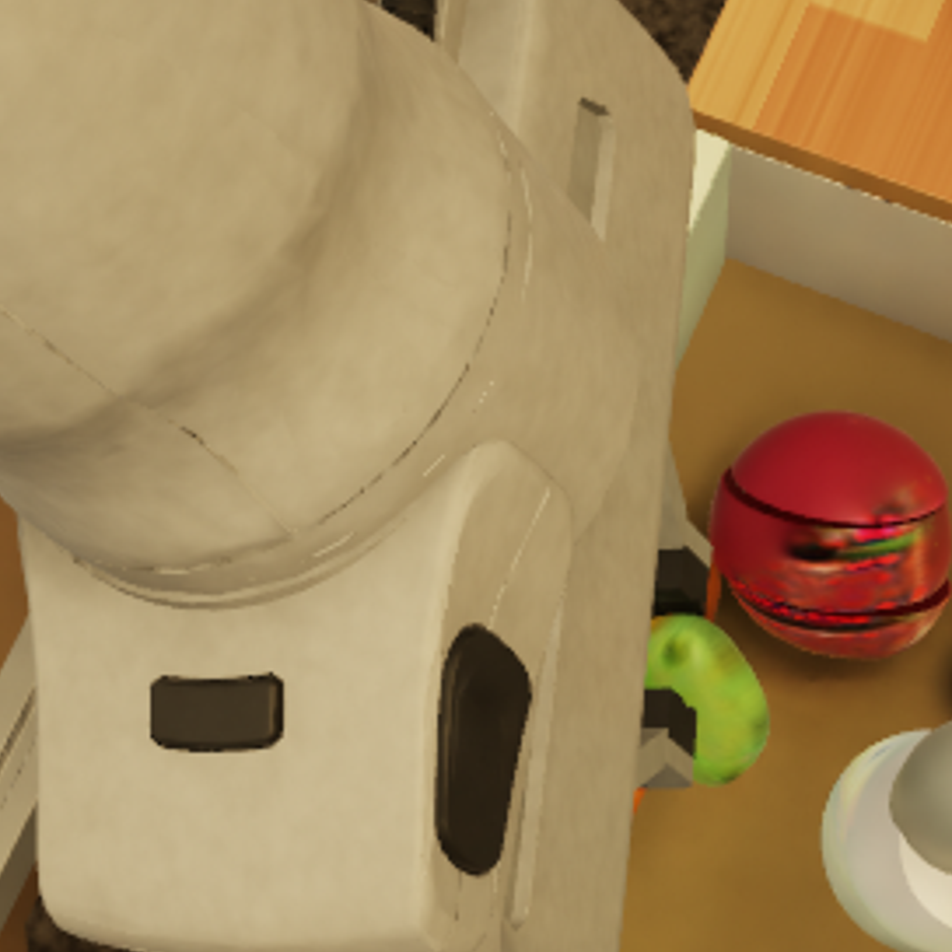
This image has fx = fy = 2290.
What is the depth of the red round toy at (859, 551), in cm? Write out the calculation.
Physical size ≈ 5.8 cm
Edge pixels: (707, 529), (948, 564)
Size in pixels = √((948 − 707)² + (564 − 529)²) = 244 px
Depth = focal length × physical size / size in pixels = 2290 × 5.8 / 244 = 54.4 cm
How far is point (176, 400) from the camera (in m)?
0.27
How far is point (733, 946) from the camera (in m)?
0.57
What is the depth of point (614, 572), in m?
0.39
